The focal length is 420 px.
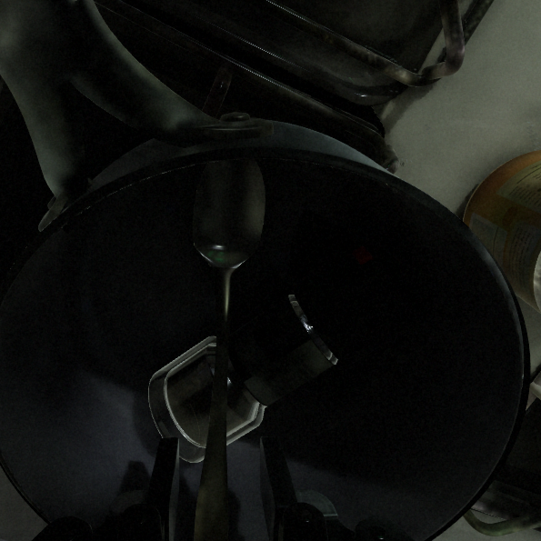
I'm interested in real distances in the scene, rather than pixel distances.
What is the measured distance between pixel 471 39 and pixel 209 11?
0.454ft

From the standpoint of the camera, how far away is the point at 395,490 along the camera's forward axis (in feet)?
0.604

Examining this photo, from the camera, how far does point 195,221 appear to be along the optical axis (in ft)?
0.590

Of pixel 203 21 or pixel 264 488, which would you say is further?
pixel 203 21

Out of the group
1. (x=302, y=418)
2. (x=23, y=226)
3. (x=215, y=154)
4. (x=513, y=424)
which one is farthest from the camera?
(x=302, y=418)

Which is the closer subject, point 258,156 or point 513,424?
point 258,156

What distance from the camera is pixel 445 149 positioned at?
0.250 meters

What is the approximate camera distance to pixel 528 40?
9.01 inches

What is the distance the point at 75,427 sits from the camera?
0.175 metres

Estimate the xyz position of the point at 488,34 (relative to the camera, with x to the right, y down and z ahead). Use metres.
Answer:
(0.111, -0.125, 0.224)

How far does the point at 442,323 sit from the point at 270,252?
0.075m

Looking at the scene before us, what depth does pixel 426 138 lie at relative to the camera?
0.807 feet

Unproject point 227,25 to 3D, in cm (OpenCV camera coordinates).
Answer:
(-2.3, -13.1, 20.6)

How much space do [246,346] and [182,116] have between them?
0.114 meters

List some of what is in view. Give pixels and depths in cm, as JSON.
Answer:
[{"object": "steel spoon", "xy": [228, 183], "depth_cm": 18.2}]

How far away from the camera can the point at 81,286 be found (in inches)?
7.50

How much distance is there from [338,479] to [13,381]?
0.140 metres

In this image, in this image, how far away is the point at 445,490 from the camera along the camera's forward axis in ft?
0.556
